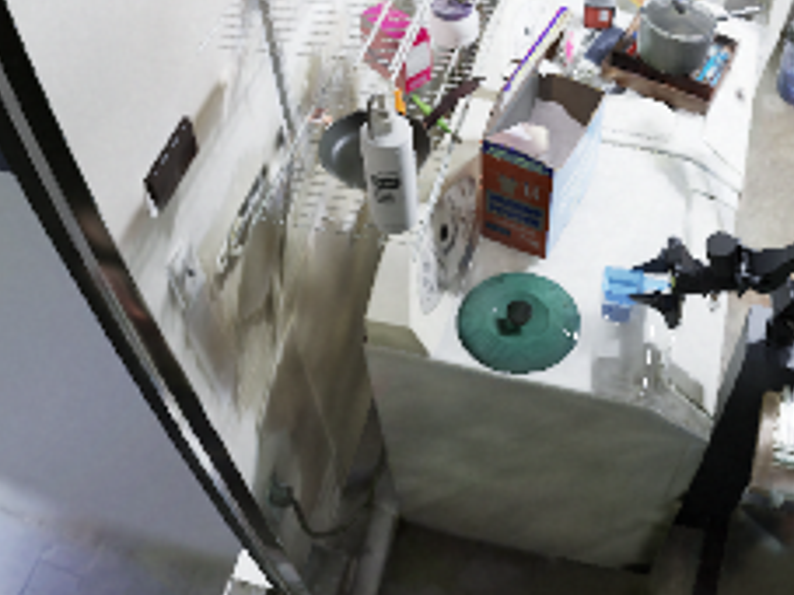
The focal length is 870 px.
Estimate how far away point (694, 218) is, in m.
1.898
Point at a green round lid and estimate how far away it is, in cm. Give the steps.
Pixel: (533, 309)
Opposite edges: (455, 323), (580, 323)
Size in the image = 580 − 455 = 125 px
Physical size ≈ 24.5 cm
Depth = focal length × physical size ÷ size in the image = 870 × 24.5 ÷ 125 = 170.5 cm
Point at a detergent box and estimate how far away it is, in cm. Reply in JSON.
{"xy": [533, 145], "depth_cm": 163.8}
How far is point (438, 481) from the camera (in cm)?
209.0
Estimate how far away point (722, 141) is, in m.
2.083
